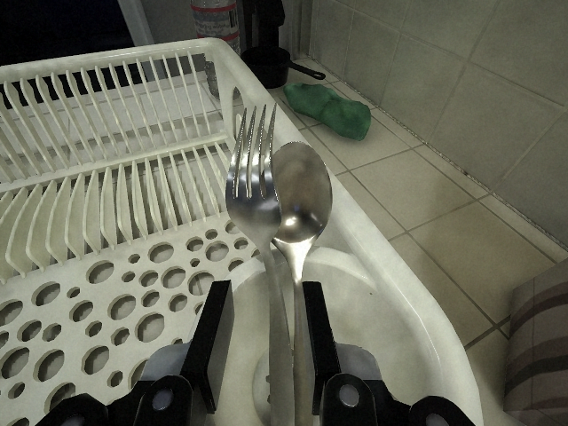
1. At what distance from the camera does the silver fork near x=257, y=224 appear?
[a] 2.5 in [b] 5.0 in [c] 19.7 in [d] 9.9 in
b
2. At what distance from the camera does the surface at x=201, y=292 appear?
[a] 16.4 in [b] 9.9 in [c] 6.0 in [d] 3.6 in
b
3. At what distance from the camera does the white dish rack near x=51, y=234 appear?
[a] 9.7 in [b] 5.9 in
a
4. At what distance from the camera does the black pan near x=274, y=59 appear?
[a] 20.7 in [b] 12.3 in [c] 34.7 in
a
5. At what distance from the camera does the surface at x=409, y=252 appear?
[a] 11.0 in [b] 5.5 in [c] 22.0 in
a
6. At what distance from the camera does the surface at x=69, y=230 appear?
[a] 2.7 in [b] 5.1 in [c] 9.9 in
c
